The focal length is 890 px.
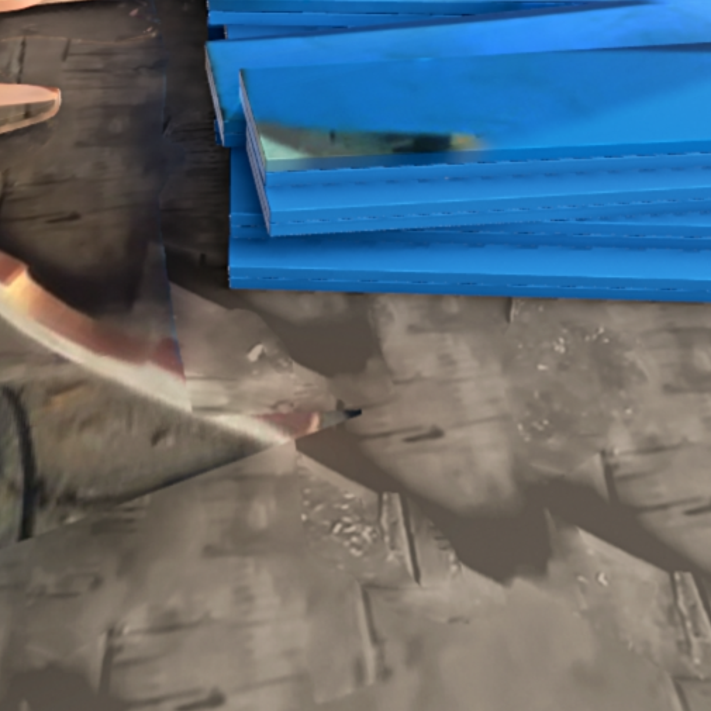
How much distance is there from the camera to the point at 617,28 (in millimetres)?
520

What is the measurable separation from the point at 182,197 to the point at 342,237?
9.8cm

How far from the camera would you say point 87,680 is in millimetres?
302

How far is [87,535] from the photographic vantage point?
0.341 m

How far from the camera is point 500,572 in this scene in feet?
1.145

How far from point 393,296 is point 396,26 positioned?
0.528 ft

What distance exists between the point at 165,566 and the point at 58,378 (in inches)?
4.34

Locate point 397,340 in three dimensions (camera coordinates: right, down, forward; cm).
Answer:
(1.8, -0.6, 42.5)

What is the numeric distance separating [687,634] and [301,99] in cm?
28.5

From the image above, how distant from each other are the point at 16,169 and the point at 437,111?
0.227 m

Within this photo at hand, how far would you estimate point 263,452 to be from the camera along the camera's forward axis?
376 mm

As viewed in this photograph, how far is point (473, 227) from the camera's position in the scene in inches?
17.31

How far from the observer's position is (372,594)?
337 mm

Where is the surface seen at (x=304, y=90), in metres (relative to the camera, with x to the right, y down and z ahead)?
(-0.026, -0.123, 0.440)

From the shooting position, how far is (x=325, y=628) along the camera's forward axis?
325 millimetres

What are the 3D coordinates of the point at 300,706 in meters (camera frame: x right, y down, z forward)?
(-0.019, 0.125, 0.305)

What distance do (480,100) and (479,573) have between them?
0.223m

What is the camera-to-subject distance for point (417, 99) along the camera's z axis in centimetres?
44.1
